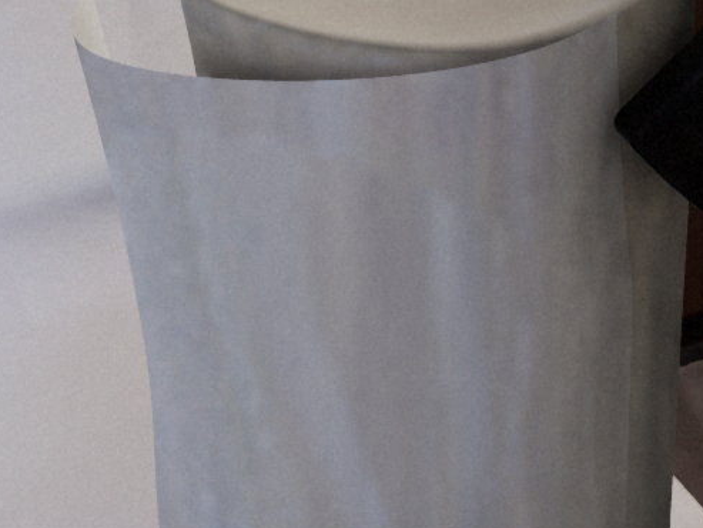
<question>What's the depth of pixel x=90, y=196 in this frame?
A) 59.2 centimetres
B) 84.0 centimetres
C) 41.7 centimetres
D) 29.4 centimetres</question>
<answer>B) 84.0 centimetres</answer>
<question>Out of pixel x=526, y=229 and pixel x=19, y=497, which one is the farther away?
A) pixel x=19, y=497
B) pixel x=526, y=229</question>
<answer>A) pixel x=19, y=497</answer>
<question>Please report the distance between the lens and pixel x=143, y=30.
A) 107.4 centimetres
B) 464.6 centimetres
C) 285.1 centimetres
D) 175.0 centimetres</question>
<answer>A) 107.4 centimetres</answer>
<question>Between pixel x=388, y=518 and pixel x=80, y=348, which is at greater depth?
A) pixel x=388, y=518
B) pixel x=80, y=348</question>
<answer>B) pixel x=80, y=348</answer>
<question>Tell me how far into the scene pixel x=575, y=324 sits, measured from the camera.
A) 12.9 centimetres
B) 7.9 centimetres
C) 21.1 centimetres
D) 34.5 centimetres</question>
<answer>C) 21.1 centimetres</answer>
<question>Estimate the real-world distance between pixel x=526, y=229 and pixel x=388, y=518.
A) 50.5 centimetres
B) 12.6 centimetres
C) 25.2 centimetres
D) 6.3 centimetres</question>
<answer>D) 6.3 centimetres</answer>
